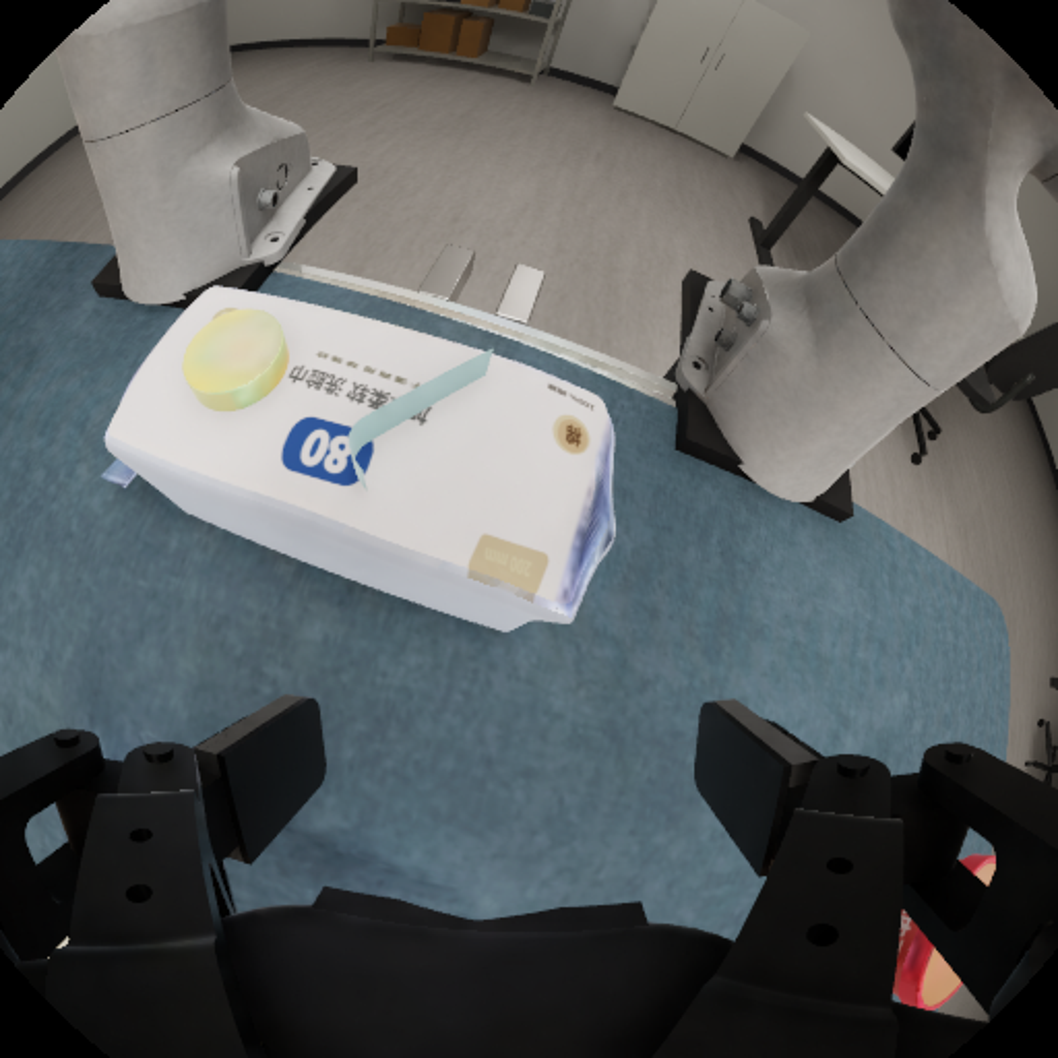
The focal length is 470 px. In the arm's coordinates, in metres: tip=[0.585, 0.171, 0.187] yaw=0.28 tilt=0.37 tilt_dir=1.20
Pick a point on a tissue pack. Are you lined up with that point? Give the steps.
Tissue pack: pixel (490, 507)
Going straight down, the gripper lands at: (458, 708)
Error right in the image ≈ 0.002 m
Error up in the image ≈ 0.072 m
Image right, in the arm's axes = (cos(yaw), sin(yaw)) = (cos(0.28), sin(0.28)) = (0.961, 0.276)
Image up, in the arm's axes = (-sin(yaw), cos(yaw)) = (-0.276, 0.961)
Move = error right × image right + error up × image up = 0.002 × (0.961, 0.276) + 0.072 × (-0.276, 0.961) = (-0.018, 0.070) m
New position = tip + move = (0.585, 0.171) + (-0.018, 0.070) = (0.567, 0.241) m
Length of the move = √((-0.018)² + 0.070²) = 0.072 m
Lined up (within 0.02 m)? 0.072 ≥ 0.02, so no
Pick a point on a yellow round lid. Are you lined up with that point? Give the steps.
Yellow round lid: pixel (238, 368)
Going straight down, the gripper lands at: (458, 708)
Error right in the image ≈ -0.097 m
Error up in the image ≈ 0.114 m
Image right, in the arm's axes = (cos(yaw), sin(yaw)) = (cos(0.28), sin(0.28)) = (0.961, 0.276)
Image up, in the arm's axes = (-sin(yaw), cos(yaw)) = (-0.276, 0.961)
Move = error right × image right + error up × image up = -0.097 × (0.961, 0.276) + 0.114 × (-0.276, 0.961) = (-0.125, 0.083) m
New position = tip + move = (0.585, 0.171) + (-0.125, 0.083) = (0.460, 0.254) m
Length of the move = √((-0.125)² + 0.083²) = 0.150 m
Lined up (within 0.02 m)? 0.150 ≥ 0.02, so no
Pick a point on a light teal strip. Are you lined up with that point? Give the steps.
Light teal strip: pixel (414, 401)
Going straight down, the gripper lands at: (458, 708)
Error right in the image ≈ -0.029 m
Error up in the image ≈ 0.106 m
Image right, in the arm's axes = (cos(yaw), sin(yaw)) = (cos(0.28), sin(0.28)) = (0.961, 0.276)
Image up, in the arm's axes = (-sin(yaw), cos(yaw)) = (-0.276, 0.961)
Move = error right × image right + error up × image up = -0.029 × (0.961, 0.276) + 0.106 × (-0.276, 0.961) = (-0.057, 0.094) m
New position = tip + move = (0.585, 0.171) + (-0.057, 0.094) = (0.528, 0.265) m
Length of the move = √((-0.057)² + 0.094²) = 0.110 m
Lined up (within 0.02 m)? 0.110 ≥ 0.02, so no
